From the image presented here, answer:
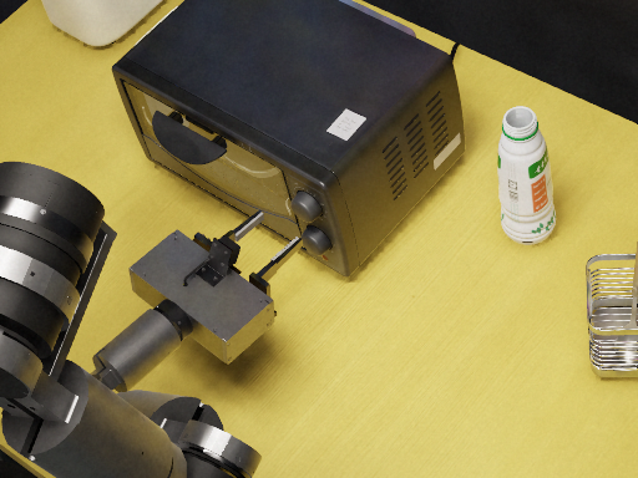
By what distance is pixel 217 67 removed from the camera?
1.806m

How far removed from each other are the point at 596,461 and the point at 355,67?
0.522 metres

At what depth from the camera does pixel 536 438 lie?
165.8cm

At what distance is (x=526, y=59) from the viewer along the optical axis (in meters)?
2.243

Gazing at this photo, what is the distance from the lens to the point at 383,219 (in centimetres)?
179.9

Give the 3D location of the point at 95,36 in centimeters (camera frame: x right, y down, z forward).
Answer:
(-30.9, -28.0, 211.5)

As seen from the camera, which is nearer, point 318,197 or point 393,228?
point 318,197

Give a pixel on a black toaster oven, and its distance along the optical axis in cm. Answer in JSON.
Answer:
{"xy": [314, 117], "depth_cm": 173.1}

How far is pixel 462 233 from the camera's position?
1.846 m

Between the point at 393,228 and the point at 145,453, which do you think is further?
the point at 393,228

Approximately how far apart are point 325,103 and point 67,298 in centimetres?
66.8

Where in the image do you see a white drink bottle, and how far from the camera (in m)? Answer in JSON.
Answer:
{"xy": [520, 199], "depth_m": 1.751}

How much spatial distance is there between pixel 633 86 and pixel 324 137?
620 mm

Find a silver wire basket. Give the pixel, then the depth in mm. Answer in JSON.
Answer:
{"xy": [606, 352], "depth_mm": 1697}

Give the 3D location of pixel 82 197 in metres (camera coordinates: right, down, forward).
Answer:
(-0.178, -0.031, 1.153)

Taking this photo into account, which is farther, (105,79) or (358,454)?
(105,79)

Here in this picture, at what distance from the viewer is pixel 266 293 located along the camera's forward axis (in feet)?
5.385

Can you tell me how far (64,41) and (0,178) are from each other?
41.54 inches

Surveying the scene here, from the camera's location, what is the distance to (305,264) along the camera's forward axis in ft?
6.088

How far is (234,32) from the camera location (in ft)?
6.024
